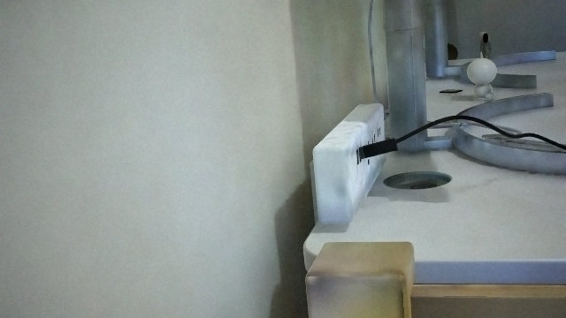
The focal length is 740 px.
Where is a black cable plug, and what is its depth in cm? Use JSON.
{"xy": [365, 149], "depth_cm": 63.5}
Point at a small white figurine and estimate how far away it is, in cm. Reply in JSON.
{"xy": [479, 67], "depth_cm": 115.2}
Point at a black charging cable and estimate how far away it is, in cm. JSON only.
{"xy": [398, 140], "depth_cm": 62.9}
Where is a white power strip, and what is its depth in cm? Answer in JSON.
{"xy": [335, 195], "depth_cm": 59.6}
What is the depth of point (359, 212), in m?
0.656
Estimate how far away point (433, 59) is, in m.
1.469
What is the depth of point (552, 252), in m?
0.519
